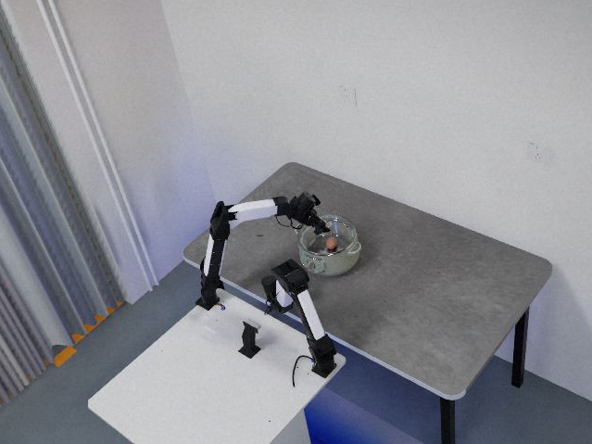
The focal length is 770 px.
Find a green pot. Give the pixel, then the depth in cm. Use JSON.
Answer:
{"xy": [333, 266], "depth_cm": 308.4}

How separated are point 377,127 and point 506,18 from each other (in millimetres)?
835

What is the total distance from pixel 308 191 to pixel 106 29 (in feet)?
3.878

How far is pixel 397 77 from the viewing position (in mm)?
2989

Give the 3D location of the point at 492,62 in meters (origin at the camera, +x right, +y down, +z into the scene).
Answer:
(0.676, -0.548, 2.664)

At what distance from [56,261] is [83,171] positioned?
0.504 meters

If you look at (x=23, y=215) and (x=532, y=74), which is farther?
(x=23, y=215)

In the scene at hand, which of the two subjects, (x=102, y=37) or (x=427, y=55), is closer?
(x=427, y=55)

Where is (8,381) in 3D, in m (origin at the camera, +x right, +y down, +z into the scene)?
(-1.413, 0.784, 3.774)

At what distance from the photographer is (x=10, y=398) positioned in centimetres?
388.3

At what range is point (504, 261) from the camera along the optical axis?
3.073 meters

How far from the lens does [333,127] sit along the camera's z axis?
3.418 meters

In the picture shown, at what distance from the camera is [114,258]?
4.026 m

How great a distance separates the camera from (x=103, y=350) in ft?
13.228

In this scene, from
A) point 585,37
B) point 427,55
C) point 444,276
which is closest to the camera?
point 585,37

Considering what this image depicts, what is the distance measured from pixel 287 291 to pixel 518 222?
1.013 meters

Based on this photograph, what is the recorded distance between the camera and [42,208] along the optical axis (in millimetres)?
3588

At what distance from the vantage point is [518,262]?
305.9cm
